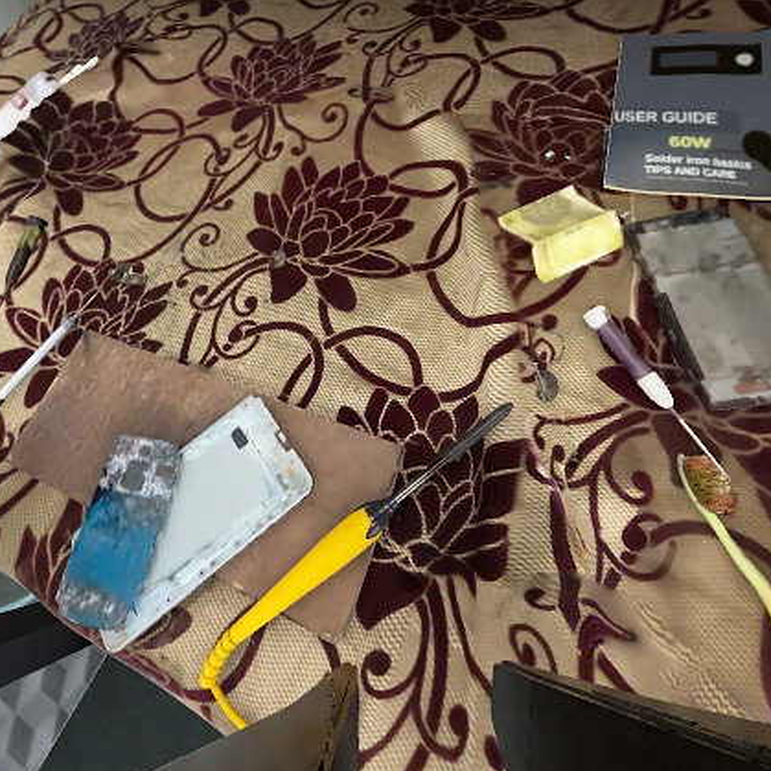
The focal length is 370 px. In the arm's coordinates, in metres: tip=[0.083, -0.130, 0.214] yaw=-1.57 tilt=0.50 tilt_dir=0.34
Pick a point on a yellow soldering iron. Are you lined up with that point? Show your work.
Yellow soldering iron: pixel (354, 534)
Spot straight below the gripper: (431, 529)
Offset right in the picture ≈ -0.043 m
Offset up in the picture ≈ 0.000 m
Picture right, in the arm's axes = (cos(yaw), sin(yaw)) = (cos(-1.57), sin(-1.57)) = (0.001, -1.000)
Picture up, in the arm's axes = (-sin(yaw), cos(yaw)) = (1.000, 0.001)
Move = offset right * picture right + offset up * picture up = -0.043 * (0.001, -1.000) + 0.000 * (1.000, 0.001) = (0.000, 0.043) m
New position = tip + move = (0.083, -0.130) + (0.000, 0.043) = (0.083, -0.087) m
Distance to move = sqrt(0.000^2 + 0.043^2) = 0.043 m
Lined up (within 0.02 m)? 0.043 >= 0.02, so no
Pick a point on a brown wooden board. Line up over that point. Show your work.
Brown wooden board: pixel (54, 448)
Spot straight below the gripper: (431, 529)
Offset right in the picture ≈ -0.285 m
Offset up in the picture ≈ 0.052 m
Picture right, in the arm's axes = (cos(yaw), sin(yaw)) = (cos(-1.57), sin(-1.57)) = (0.001, -1.000)
Picture up, in the arm's axes = (-sin(yaw), cos(yaw)) = (1.000, 0.001)
Move = offset right * picture right + offset up * picture up = -0.285 * (0.001, -1.000) + 0.052 * (1.000, 0.001) = (0.052, 0.285) m
New position = tip + move = (0.083, -0.130) + (0.052, 0.285) = (0.135, 0.155) m
Distance to move = sqrt(0.052^2 + 0.285^2) = 0.290 m
Lined up before the move (within 0.02 m)? 0.290 >= 0.02, so no
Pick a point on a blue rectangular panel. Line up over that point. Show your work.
Blue rectangular panel: pixel (131, 464)
Spot straight below the gripper: (431, 529)
Offset right in the picture ≈ -0.205 m
Offset up in the picture ≈ 0.039 m
Picture right, in the arm's axes = (cos(yaw), sin(yaw)) = (cos(-1.57), sin(-1.57)) = (0.001, -1.000)
Picture up, in the arm's axes = (-sin(yaw), cos(yaw)) = (1.000, 0.001)
Move = offset right * picture right + offset up * picture up = -0.205 * (0.001, -1.000) + 0.039 * (1.000, 0.001) = (0.039, 0.205) m
New position = tip + move = (0.083, -0.130) + (0.039, 0.205) = (0.122, 0.075) m
Distance to move = sqrt(0.039^2 + 0.205^2) = 0.209 m
Lined up before the move (within 0.02 m)? 0.209 >= 0.02, so no
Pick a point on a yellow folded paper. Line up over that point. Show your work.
Yellow folded paper: pixel (567, 230)
Spot straight below the gripper: (431, 529)
Offset right in the picture ≈ 0.119 m
Offset up in the picture ≈ 0.212 m
Picture right, in the arm's axes = (cos(yaw), sin(yaw)) = (cos(-1.57), sin(-1.57)) = (0.001, -1.000)
Picture up, in the arm's axes = (-sin(yaw), cos(yaw)) = (1.000, 0.001)
Move = offset right * picture right + offset up * picture up = 0.119 * (0.001, -1.000) + 0.212 * (1.000, 0.001) = (0.212, -0.119) m
New position = tip + move = (0.083, -0.130) + (0.212, -0.119) = (0.295, -0.249) m
Distance to move = sqrt(0.212^2 + (-0.119)^2) = 0.243 m
Lined up before the move (within 0.02 m)? 0.243 >= 0.02, so no
